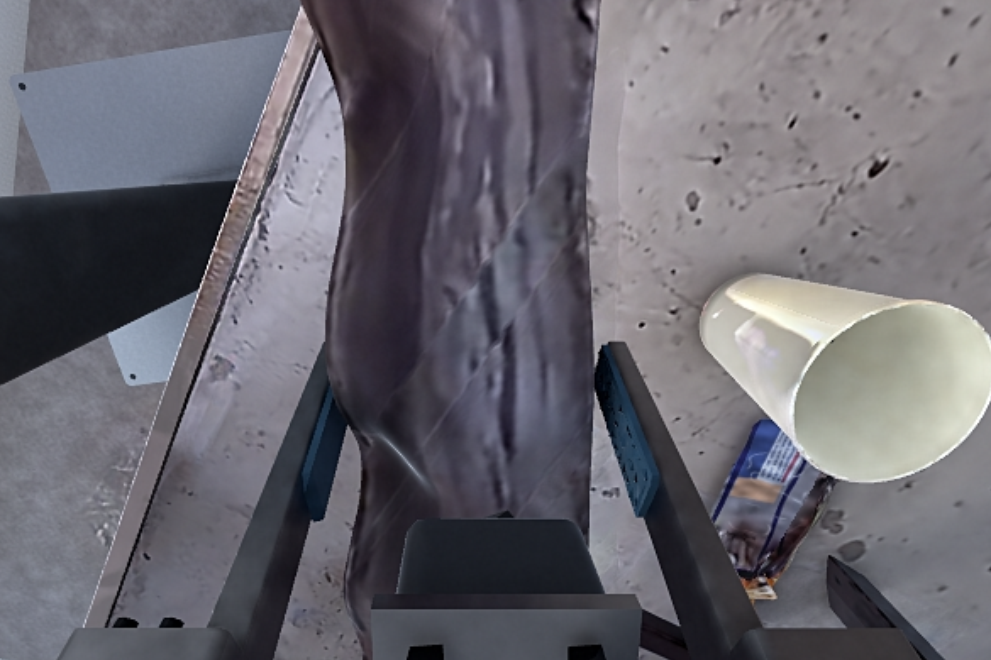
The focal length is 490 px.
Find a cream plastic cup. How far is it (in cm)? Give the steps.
Pixel: (769, 330)
Endpoints: (827, 475), (857, 291)
Size in the image = √((857 - 827)² + (475 - 291)²) = 186 px
Actual size ≈ 8.3 cm
Distance from the camera = focal length · actual size / size in the image = 490 · 8.3 / 186 = 21.9 cm
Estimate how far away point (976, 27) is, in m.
0.26
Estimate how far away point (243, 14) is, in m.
1.03
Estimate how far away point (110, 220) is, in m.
0.50
